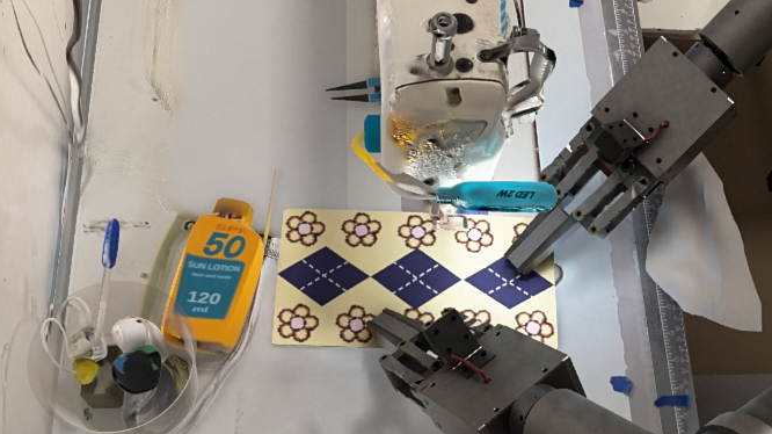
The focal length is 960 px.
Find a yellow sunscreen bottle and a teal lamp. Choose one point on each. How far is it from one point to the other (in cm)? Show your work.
Yellow sunscreen bottle: at (203, 270), depth ≈ 80.0 cm
Teal lamp: at (524, 196), depth ≈ 70.5 cm
Difference across the image ≈ 26.4 cm
Depth difference = 80.0 − 70.5 = 9.5 cm
Total distance = √(difference across the image² + depth difference²) = √(26.4² + 9.5²) = 28.1 cm
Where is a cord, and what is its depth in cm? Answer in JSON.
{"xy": [224, 377], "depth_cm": 78.1}
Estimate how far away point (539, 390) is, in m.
0.617
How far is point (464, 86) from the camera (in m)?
0.647
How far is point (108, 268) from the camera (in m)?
0.728
